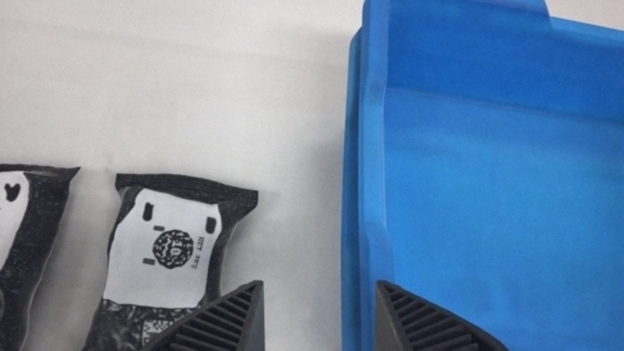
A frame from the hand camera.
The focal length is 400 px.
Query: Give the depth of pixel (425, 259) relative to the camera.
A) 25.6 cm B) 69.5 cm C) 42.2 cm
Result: A) 25.6 cm
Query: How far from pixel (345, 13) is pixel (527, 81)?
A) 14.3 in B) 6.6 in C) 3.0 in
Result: B) 6.6 in
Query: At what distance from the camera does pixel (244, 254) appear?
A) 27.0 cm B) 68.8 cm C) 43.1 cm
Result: A) 27.0 cm
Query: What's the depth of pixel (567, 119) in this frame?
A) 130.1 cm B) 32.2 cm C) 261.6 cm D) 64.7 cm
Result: B) 32.2 cm
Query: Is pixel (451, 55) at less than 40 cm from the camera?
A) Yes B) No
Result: A) Yes
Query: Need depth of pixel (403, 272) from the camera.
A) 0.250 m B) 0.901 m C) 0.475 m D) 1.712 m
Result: A) 0.250 m
